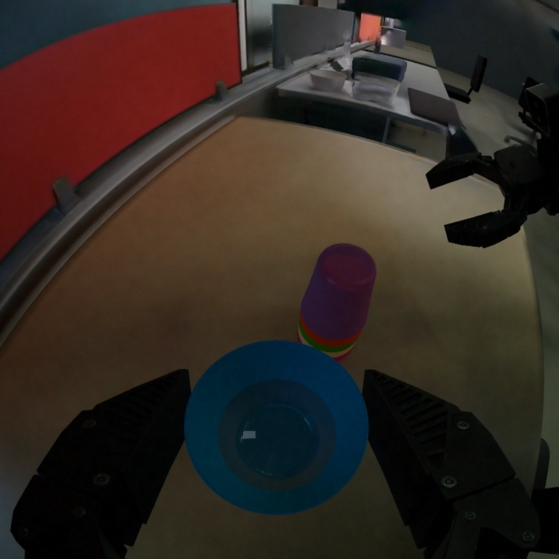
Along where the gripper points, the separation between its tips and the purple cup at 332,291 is 0.13 m.
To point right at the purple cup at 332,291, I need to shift 0.05 m to the right and 0.02 m up.
